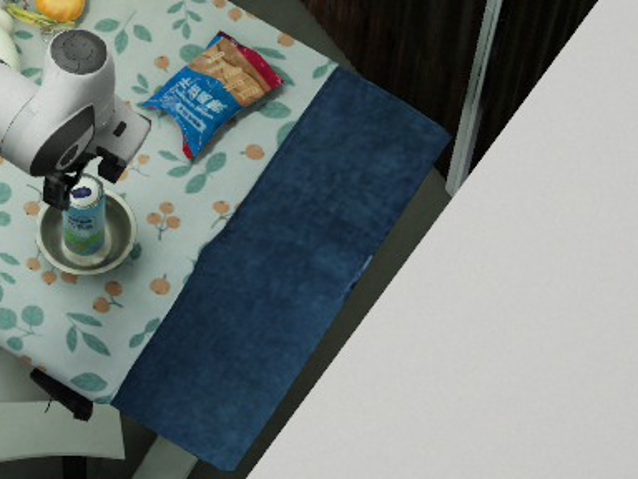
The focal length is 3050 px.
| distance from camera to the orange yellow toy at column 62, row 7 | 4.23 metres |
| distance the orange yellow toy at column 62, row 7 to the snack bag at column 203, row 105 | 0.25 metres |
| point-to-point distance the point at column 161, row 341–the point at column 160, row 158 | 0.27 metres |
